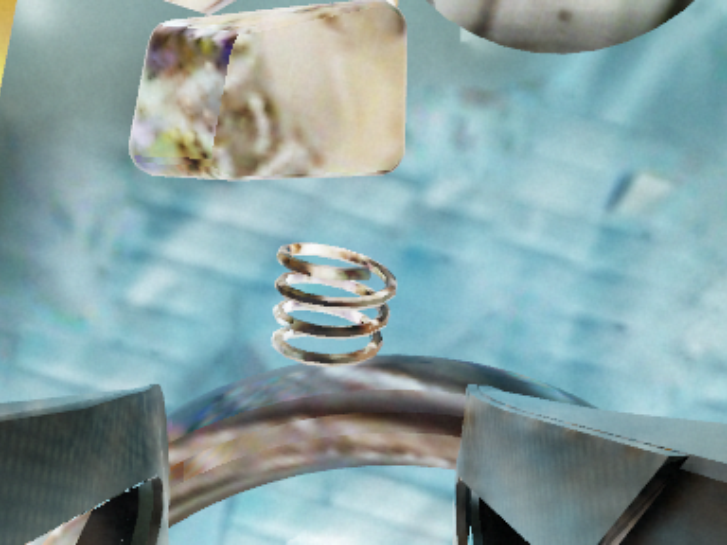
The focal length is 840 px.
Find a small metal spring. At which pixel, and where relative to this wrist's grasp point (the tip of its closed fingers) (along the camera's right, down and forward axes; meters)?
[301, 298], offset (-0.004, -0.015, 0.038)

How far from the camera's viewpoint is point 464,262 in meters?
0.156

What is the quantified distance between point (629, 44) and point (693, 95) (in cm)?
1.5

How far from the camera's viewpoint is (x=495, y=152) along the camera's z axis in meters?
0.151

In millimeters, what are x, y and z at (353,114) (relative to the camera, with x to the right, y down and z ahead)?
(-1, -21, 109)

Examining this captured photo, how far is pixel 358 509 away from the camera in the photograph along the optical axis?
0.551ft

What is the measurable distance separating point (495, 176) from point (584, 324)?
0.033 m

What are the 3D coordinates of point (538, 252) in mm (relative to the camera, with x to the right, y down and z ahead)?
(32, -4, 156)

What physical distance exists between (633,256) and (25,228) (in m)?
0.112

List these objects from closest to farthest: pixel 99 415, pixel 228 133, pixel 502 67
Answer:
pixel 99 415 → pixel 228 133 → pixel 502 67

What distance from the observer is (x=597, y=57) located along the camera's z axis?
0.485 feet

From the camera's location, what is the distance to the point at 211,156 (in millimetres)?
110

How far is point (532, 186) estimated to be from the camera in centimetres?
15.3

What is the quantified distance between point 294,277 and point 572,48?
61 millimetres

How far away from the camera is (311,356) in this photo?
0.449 feet

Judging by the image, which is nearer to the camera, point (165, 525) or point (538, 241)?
point (165, 525)

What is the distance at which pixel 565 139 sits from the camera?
151 millimetres

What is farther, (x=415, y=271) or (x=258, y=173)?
(x=415, y=271)
